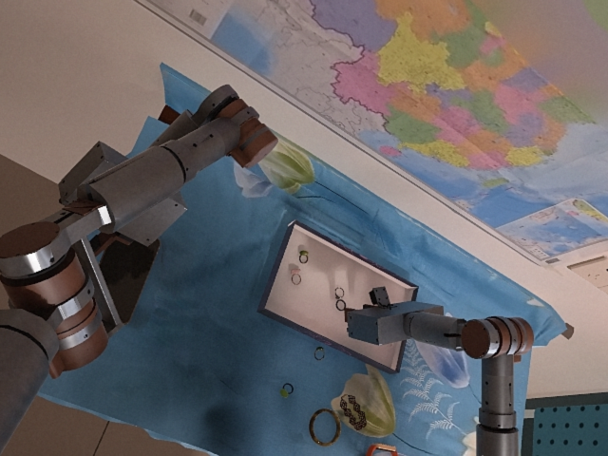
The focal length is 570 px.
Q: Tell me how far into the scene the mottled brown bangle at 339,427 sits, measured from the camera. Answer in inches.
A: 40.1 in
Q: Which one is closer up, the spot at pixel 0,359 or the spot at pixel 371,361?
A: The spot at pixel 0,359
Q: Am I right that the spot at pixel 66,354 is closer to the camera than the spot at pixel 104,254, or not? Yes or no?
A: Yes
Q: Is the spot at pixel 335,264 at a shallower depth than the spot at pixel 127,322? Yes or no?
A: No
Q: From where this photo was taken, how far away is the spot at pixel 380,351? Answer in inches.
A: 44.0 in
Q: Compute the norm of the vector from the mottled brown bangle at 339,427 to the spot at pixel 380,351. Answer in inches.
A: 6.9 in
Q: How far is the spot at pixel 0,359 located from the spot at pixel 104,254? Answer in inches.
A: 19.1 in
